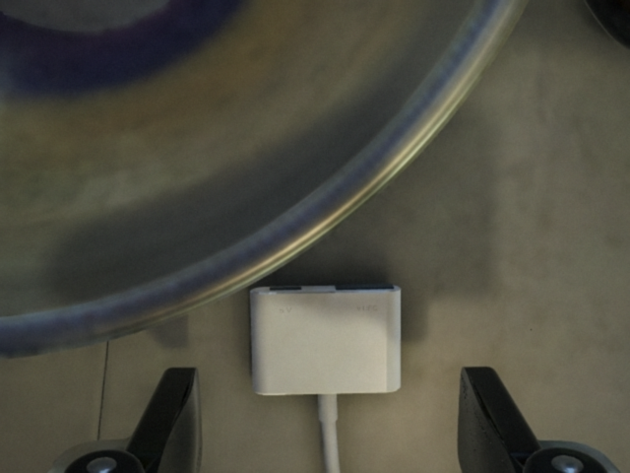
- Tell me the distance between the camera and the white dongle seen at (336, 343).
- 18 cm
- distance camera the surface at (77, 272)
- 13 cm
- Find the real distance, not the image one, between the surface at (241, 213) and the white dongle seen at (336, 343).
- 6 cm
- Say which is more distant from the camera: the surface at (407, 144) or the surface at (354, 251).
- the surface at (354, 251)
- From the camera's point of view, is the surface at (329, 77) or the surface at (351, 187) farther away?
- the surface at (329, 77)
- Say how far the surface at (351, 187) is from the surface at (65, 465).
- 6 cm
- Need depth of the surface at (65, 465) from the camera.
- 12 cm
